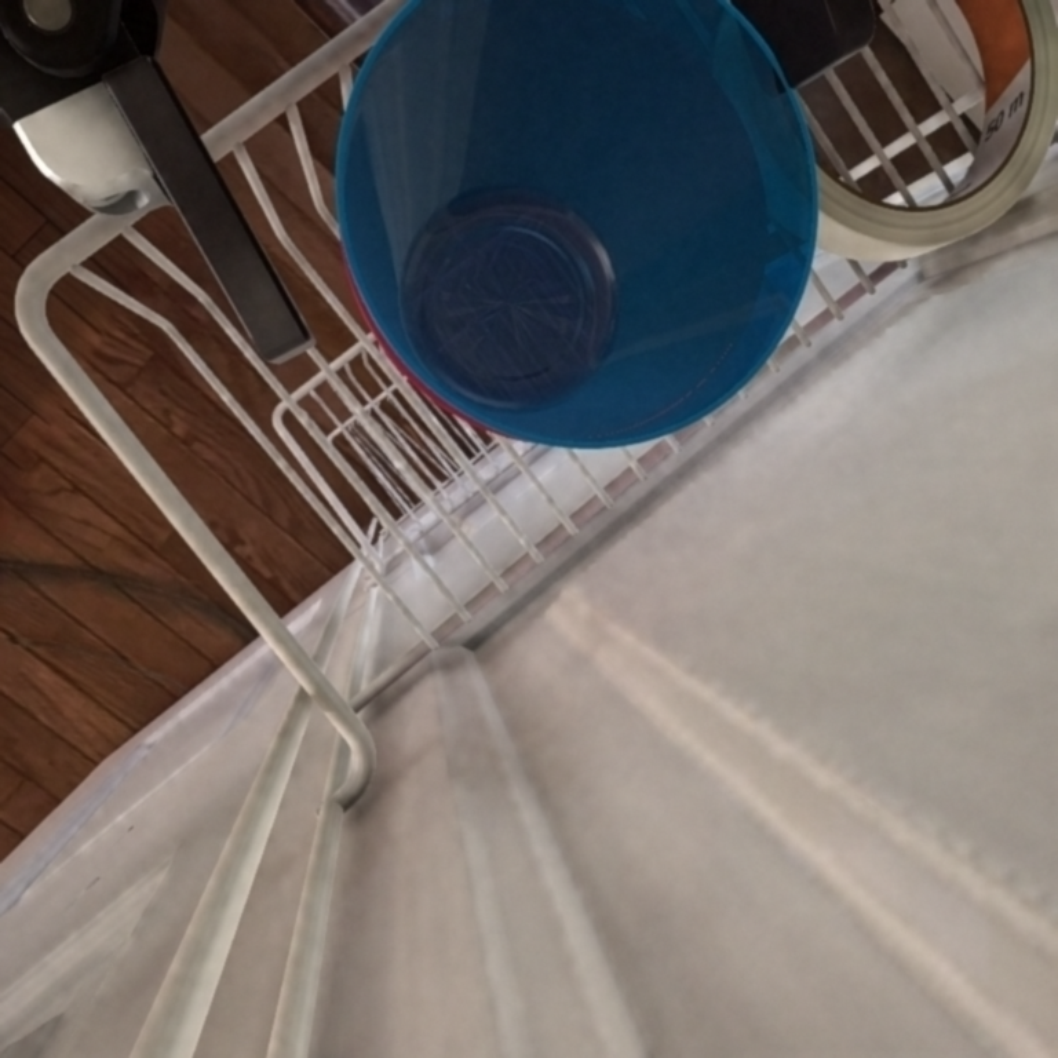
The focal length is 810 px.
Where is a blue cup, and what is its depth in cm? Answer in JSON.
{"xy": [511, 254], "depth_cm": 20.7}
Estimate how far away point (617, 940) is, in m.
0.10
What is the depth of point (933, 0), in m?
0.24
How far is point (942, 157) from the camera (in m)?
1.07
